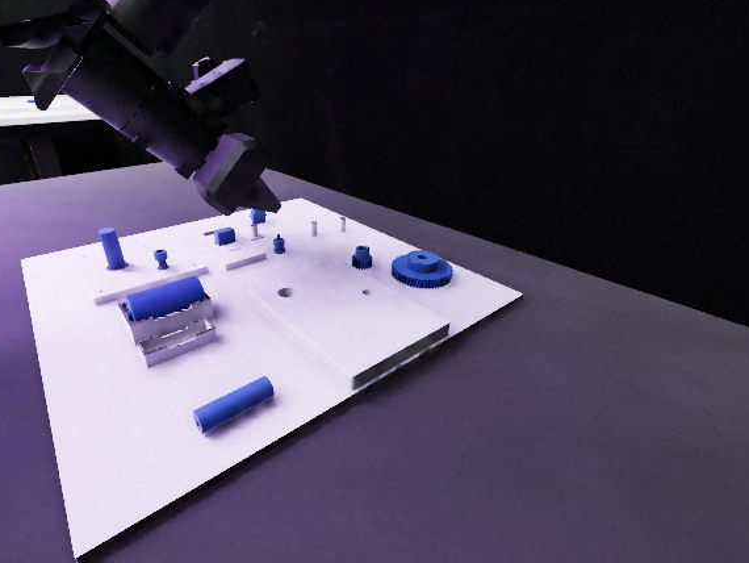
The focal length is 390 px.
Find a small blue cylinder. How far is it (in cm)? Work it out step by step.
Pixel: (239, 399)
Edge pixels: (195, 423), (272, 385)
Apparent size = √((272 - 195)² + (423 - 385)²) = 86 px
Real size ≈ 5.1 cm
Distance = focal length · real size / apparent size = 390 · 5.1 / 86 = 23.1 cm
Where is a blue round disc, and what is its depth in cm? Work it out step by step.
Pixel: (423, 276)
Edge pixels: (391, 269), (453, 269)
Apparent size = 453 - 391 = 62 px
Real size ≈ 6.3 cm
Distance = focal length · real size / apparent size = 390 · 6.3 / 62 = 39.6 cm
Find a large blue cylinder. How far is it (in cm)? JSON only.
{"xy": [175, 292], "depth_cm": 32.2}
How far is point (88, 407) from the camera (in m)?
0.26
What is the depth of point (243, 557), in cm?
18.3
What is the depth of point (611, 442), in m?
0.24
